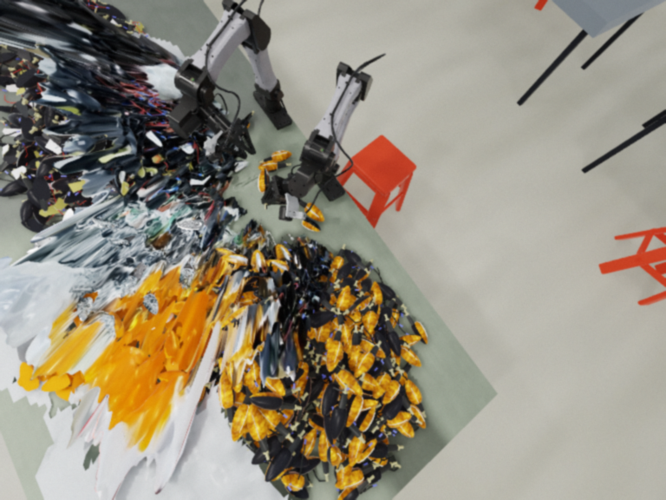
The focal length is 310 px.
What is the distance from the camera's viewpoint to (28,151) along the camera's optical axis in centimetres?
95.2

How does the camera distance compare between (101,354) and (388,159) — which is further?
(388,159)

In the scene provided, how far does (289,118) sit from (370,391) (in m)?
1.029

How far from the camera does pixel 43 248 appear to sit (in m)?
0.926

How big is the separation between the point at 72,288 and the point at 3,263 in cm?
15.5

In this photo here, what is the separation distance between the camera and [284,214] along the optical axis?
2.927ft

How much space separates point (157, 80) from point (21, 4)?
0.570 m

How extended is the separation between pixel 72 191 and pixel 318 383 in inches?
35.45

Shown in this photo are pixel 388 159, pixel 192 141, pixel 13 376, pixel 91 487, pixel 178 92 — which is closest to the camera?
pixel 91 487

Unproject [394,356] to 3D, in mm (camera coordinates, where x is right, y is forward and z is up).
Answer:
(191, 975, -332)

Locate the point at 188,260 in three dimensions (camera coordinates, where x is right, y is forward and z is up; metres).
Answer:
(-0.464, 1.001, -0.035)

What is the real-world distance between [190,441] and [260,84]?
1.100m

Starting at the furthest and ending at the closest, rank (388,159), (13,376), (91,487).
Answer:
(388,159), (13,376), (91,487)

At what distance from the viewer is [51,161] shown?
872 millimetres

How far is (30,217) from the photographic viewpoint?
3.165ft

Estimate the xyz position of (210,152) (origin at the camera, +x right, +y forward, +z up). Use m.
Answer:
(-0.342, 0.868, 0.272)

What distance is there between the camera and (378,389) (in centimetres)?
83.1

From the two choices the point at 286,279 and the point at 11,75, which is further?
the point at 11,75

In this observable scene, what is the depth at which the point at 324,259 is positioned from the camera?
1027mm

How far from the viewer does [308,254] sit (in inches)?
41.57

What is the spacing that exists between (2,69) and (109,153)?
27.68 inches

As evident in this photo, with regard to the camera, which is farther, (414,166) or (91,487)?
(414,166)

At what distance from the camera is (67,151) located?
32.39 inches
